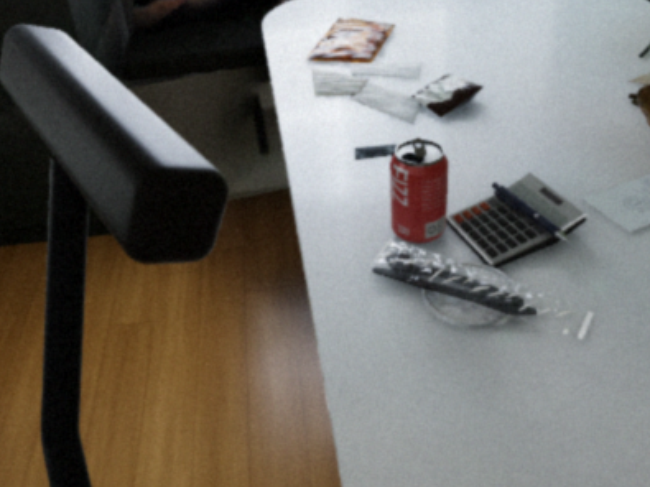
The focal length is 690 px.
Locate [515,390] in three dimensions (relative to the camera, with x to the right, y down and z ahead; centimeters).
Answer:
(18.0, 13.9, 70.7)

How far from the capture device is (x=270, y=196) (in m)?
2.298

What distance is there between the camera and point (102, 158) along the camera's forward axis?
22.1 centimetres

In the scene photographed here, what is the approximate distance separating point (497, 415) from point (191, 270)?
145.2cm

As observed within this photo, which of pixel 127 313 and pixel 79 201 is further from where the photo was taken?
pixel 127 313

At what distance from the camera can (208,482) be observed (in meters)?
1.488

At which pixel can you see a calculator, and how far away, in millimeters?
(517, 234), 866 millimeters

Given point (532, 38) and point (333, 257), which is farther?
point (532, 38)

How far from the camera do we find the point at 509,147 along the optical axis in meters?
1.048

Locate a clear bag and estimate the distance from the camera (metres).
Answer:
(486, 288), 0.795 metres

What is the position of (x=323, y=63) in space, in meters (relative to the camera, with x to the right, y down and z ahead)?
(-0.005, -0.352, 1.331)

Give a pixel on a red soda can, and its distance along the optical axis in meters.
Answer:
[423,224], 0.857 meters

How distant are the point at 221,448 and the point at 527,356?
98.0 cm

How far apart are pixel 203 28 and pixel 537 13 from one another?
106.2 cm

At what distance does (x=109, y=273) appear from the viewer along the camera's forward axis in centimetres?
203.4

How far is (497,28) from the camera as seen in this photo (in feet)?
4.570

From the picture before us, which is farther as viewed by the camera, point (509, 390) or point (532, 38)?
point (532, 38)

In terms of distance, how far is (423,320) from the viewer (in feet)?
2.576

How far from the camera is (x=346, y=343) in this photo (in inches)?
30.07

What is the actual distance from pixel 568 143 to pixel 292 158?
40.2 centimetres
